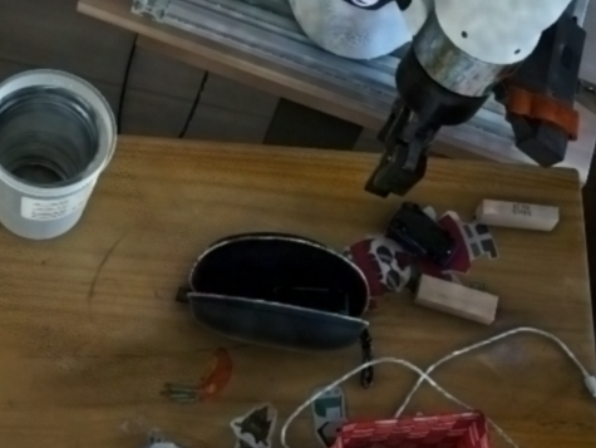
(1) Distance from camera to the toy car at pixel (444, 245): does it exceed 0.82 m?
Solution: Yes
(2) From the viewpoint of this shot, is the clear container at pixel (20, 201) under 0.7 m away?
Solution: No
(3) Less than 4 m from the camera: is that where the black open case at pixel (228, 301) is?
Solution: Yes
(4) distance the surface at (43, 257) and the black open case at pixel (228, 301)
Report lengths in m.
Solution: 0.18
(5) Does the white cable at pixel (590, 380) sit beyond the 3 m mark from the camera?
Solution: No
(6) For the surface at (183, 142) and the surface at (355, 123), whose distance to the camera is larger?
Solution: surface at (355, 123)
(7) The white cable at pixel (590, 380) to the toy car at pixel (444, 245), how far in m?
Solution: 0.18
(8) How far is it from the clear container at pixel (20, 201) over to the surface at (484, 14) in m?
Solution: 0.45
